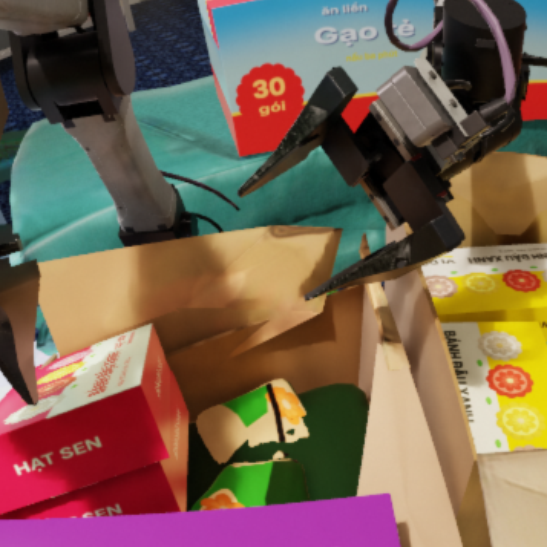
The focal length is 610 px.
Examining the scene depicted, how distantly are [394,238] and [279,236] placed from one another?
13.7 cm

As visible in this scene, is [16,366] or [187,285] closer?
[16,366]

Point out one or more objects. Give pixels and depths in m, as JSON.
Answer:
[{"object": "red product box", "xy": [108, 389], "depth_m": 0.366}]

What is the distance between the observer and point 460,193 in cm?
73.9

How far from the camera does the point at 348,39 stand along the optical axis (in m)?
0.952

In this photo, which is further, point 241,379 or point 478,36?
point 241,379

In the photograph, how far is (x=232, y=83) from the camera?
0.963 m

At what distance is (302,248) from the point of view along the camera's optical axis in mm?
578

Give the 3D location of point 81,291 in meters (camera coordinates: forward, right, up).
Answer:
(0.571, -0.186, -0.016)

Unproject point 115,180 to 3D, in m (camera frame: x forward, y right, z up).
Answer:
(0.600, -0.158, 0.098)

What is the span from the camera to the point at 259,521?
0.308 m

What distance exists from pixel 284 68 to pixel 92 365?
26.22 inches

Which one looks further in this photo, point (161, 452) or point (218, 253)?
point (218, 253)

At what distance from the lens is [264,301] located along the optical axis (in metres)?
0.579

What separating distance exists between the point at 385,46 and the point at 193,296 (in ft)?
2.035

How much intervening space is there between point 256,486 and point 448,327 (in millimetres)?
273

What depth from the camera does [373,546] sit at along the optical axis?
0.995 ft

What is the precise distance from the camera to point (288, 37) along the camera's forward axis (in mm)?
934
